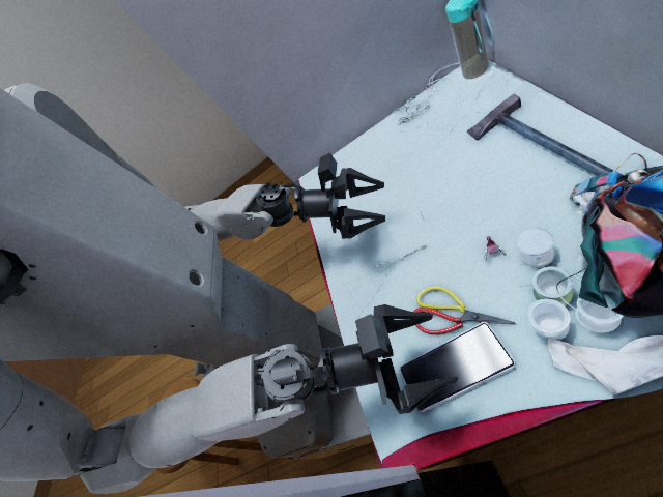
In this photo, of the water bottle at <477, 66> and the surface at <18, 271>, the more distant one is the water bottle at <477, 66>.
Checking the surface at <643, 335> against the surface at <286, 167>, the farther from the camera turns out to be the surface at <286, 167>.
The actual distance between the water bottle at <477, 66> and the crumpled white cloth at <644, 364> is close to 70.3 centimeters.
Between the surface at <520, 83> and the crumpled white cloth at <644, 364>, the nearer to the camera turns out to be the crumpled white cloth at <644, 364>.
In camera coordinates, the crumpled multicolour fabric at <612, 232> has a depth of 36.3 centimeters.
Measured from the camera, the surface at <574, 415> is 94.6 centimeters away.
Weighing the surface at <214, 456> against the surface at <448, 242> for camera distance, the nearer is the surface at <448, 242>.
